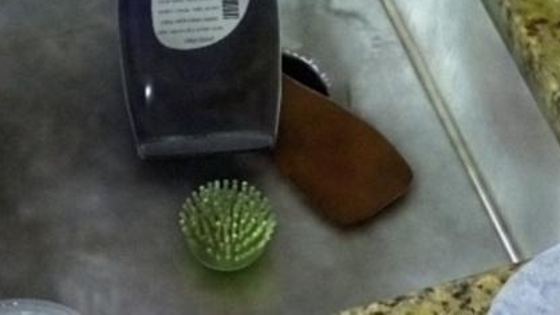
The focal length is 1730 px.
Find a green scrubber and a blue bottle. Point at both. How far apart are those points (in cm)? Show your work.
Green scrubber: pixel (229, 236), depth ≈ 113.2 cm
Blue bottle: pixel (223, 36), depth ≈ 118.1 cm
Offset in the image plane ≈ 13.1 cm
Depth offset = 118.1 − 113.2 = 4.9 cm
Distance = √(offset in the image plane² + depth offset²) = √(13.1² + 4.9²) = 14.0 cm
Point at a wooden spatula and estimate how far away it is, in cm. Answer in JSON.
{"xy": [358, 169], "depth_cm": 119.7}
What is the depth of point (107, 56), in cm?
125.2
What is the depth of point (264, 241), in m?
1.132
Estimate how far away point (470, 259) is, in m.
1.163
